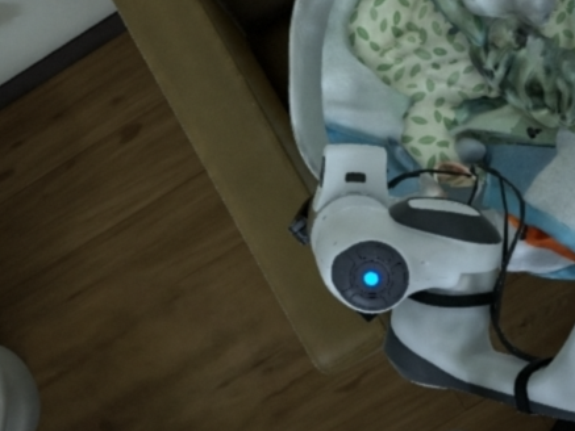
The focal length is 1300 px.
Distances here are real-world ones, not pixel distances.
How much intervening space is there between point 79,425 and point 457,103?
3.815 ft

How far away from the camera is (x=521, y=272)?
227.7 cm

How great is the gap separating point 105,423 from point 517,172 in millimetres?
1190

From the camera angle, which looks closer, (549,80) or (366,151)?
(366,151)

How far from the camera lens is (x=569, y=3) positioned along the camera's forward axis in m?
1.475

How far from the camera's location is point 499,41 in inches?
58.09

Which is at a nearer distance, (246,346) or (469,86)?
(469,86)

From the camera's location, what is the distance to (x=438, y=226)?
1.228 m

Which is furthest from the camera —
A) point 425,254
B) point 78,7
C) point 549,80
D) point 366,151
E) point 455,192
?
point 78,7

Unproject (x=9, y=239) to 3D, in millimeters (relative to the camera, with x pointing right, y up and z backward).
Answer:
(-523, -46, -2438)

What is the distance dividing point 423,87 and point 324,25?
0.179 m

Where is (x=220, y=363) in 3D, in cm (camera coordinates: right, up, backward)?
(-12.2, -26.8, -235.9)

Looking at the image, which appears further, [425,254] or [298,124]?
[298,124]

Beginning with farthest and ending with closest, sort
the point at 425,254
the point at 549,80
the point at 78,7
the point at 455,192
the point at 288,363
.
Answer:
the point at 288,363
the point at 78,7
the point at 455,192
the point at 549,80
the point at 425,254

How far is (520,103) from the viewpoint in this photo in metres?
1.487

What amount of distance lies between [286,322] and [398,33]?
900 mm

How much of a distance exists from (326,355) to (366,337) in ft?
0.177

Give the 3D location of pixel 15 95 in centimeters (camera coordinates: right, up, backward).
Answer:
(-51.0, 22.5, -241.8)

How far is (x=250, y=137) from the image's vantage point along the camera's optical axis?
5.365 ft

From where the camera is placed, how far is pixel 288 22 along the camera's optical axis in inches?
74.53

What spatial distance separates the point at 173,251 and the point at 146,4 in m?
0.795

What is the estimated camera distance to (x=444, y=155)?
1512mm

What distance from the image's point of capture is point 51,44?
2.286 m
